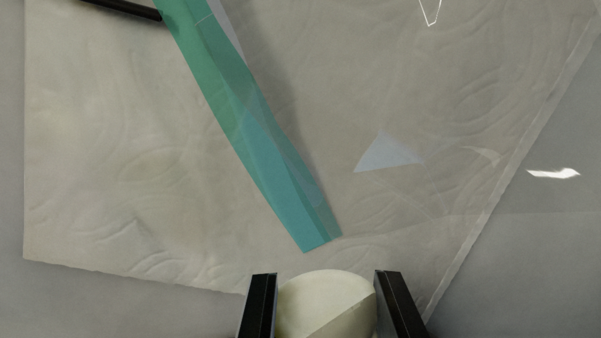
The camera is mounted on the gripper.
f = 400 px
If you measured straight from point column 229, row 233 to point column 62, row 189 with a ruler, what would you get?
approx. 64 millimeters
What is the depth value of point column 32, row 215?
approx. 151 millimeters
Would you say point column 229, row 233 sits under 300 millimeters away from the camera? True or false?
true
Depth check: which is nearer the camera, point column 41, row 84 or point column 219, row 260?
point column 41, row 84
